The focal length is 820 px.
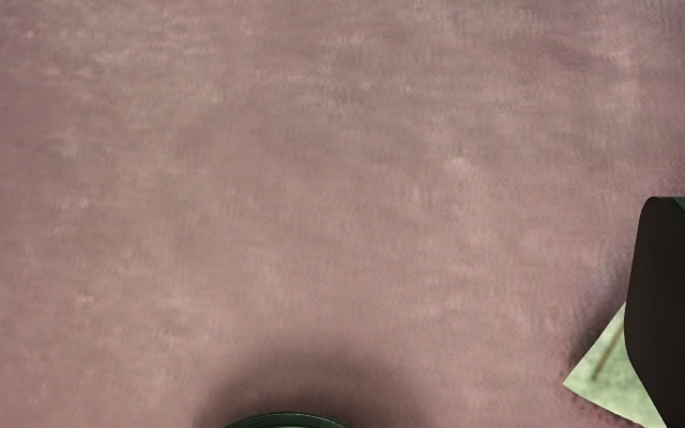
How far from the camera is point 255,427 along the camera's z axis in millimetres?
256

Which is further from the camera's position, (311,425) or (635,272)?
(311,425)

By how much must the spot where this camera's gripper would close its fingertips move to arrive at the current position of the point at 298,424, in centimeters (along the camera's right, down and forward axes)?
(-0.7, 6.2, 15.2)

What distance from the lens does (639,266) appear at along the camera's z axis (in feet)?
0.320

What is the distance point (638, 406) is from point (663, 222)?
0.178 metres

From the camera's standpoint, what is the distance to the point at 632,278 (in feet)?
0.329

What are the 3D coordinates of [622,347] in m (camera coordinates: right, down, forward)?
(0.089, 0.043, 0.262)

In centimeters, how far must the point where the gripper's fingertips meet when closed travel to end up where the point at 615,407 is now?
18.2

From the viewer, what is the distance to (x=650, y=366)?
0.094m

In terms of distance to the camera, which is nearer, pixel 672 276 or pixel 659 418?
pixel 672 276

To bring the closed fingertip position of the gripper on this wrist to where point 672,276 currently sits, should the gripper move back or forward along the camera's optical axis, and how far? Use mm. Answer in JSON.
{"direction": "back", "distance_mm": 18}

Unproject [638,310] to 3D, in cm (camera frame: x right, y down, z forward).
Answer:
(3.5, 1.2, 9.8)

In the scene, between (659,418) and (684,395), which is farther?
(659,418)

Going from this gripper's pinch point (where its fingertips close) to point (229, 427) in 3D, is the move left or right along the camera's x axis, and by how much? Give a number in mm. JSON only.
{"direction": "left", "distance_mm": 27}

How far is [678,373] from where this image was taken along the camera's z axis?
8.6 centimetres

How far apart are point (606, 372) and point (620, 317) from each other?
0.020 metres

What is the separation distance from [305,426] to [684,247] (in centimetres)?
19.0

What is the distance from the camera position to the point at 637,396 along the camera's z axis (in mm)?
251

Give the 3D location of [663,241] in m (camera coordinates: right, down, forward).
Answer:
(0.035, 0.003, 0.090)

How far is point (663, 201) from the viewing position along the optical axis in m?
0.091

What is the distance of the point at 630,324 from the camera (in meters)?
0.101

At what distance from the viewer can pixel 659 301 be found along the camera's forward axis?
9.1 cm
